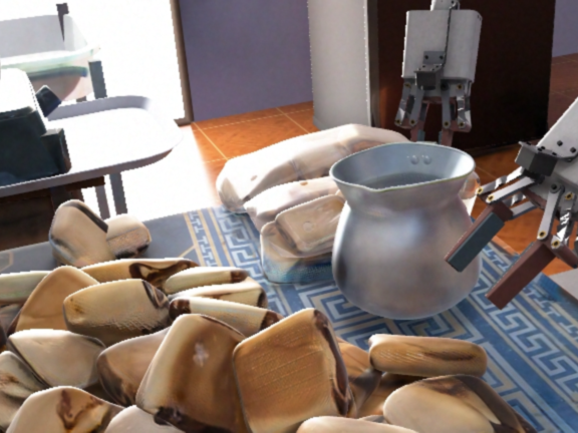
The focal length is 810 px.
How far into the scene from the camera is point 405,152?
94.8cm

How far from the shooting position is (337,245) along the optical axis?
2.989 feet

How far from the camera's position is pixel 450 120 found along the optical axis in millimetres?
967

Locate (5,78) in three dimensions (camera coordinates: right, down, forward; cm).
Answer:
(-48.0, -23.4, 138.5)

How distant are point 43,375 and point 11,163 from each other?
56.6 centimetres

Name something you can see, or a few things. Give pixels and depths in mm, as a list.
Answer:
- grey tray (118, 133): 1419 mm
- steel jug (388, 273): 858 mm
- golden pastry (448, 359): 763 mm
- rolled pastry (128, 316): 769 mm

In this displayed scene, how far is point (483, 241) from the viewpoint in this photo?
0.728 m

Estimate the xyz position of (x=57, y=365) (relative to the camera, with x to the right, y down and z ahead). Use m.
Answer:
(-0.207, 0.134, 0.732)

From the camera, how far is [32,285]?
938mm

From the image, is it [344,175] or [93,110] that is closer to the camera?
[344,175]

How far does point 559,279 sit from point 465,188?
0.639 m

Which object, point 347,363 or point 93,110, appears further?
point 93,110

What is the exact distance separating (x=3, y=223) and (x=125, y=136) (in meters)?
0.258

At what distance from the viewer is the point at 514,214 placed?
730 millimetres

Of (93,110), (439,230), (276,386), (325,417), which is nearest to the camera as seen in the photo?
(325,417)

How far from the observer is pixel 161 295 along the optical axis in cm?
80.7

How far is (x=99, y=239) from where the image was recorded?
3.482ft

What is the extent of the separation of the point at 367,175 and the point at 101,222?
0.375 meters
